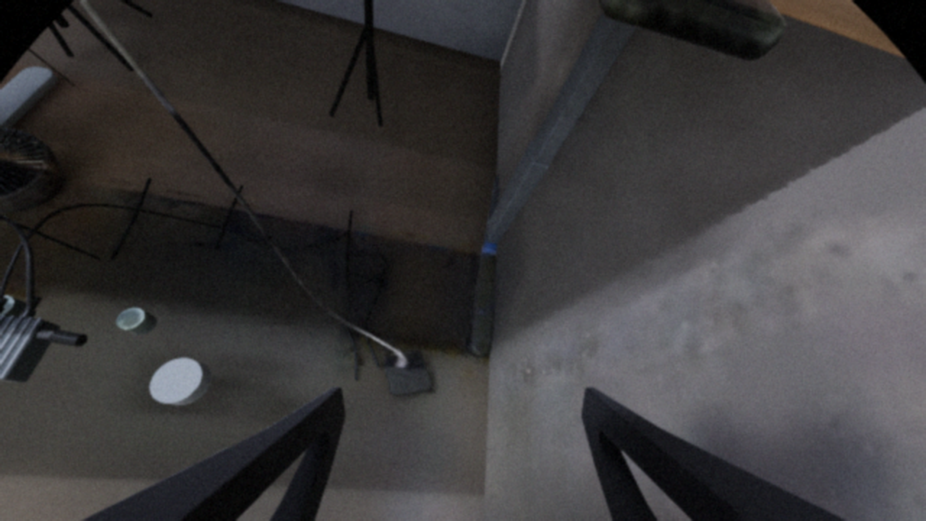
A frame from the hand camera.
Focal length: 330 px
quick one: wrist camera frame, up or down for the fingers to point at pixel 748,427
down
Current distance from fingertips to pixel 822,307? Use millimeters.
265
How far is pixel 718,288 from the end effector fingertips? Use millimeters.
292
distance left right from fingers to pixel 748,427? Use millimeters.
221 to the right
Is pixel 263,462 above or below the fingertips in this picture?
below
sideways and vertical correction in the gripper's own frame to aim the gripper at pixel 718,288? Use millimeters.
232 to the right, 32 down
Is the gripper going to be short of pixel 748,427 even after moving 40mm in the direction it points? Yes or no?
yes
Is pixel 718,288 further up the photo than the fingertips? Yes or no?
yes
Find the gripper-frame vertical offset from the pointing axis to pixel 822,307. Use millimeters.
13 down
